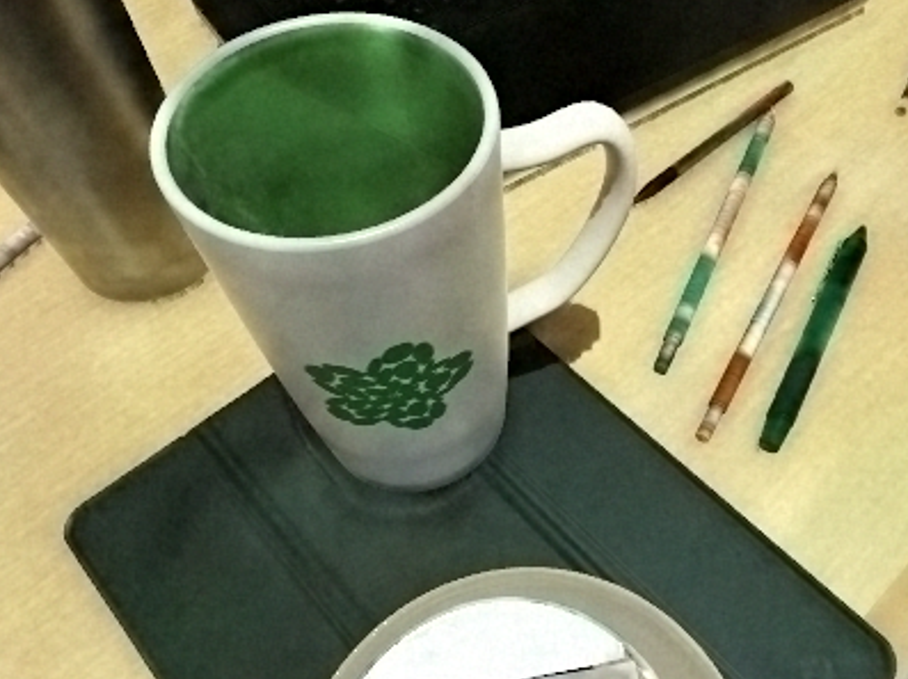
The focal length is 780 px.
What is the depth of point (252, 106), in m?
0.22
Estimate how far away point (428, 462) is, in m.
0.28
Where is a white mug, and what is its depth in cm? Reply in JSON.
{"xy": [309, 122], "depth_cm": 23.6}
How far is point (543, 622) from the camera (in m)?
0.11
